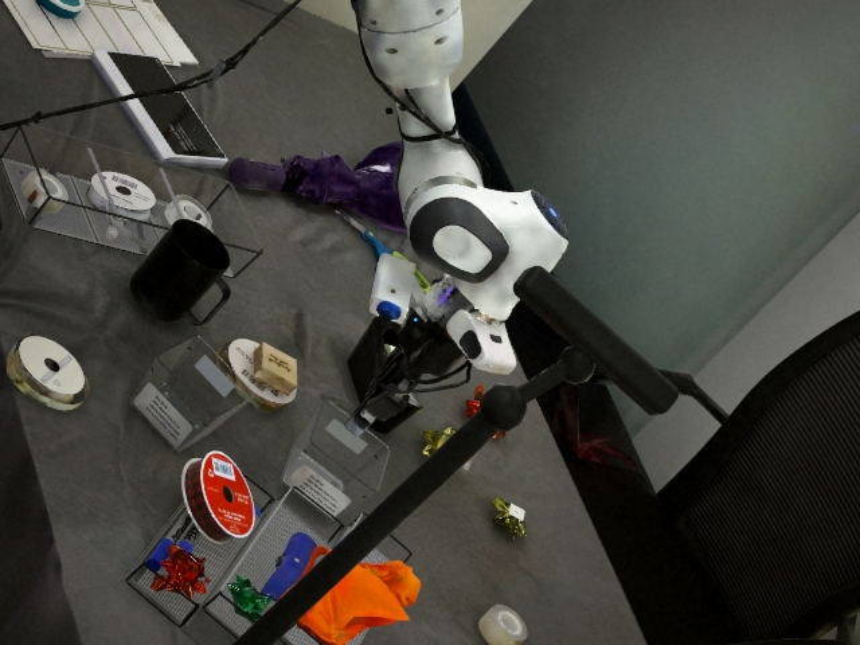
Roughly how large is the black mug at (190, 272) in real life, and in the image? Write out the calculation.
Actual span: about 12.3 cm
Opposite edges: (154, 319), (218, 238)
Apparent span = sqrt((218 - 154)^2 + (319 - 238)^2) = 103 px
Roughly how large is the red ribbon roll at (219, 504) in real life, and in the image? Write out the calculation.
Actual span: about 9.1 cm
Opposite edges: (201, 458), (233, 537)
Apparent span = sqrt((233 - 201)^2 + (537 - 458)^2) = 85 px
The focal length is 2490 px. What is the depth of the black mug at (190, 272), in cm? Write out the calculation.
Distance = focal length * actual span / apparent span = 2490 * 12.3 / 103 = 297.3 cm
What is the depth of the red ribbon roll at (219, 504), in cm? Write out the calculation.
Distance = focal length * actual span / apparent span = 2490 * 9.1 / 85 = 266.6 cm
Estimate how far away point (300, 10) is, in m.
3.79
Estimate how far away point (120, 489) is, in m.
2.66
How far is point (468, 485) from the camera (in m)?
3.13
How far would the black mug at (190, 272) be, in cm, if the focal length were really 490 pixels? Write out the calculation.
Distance = focal length * actual span / apparent span = 490 * 12.3 / 103 = 58.5 cm
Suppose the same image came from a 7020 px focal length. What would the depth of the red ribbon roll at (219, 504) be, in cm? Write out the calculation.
Distance = focal length * actual span / apparent span = 7020 * 9.1 / 85 = 751.6 cm
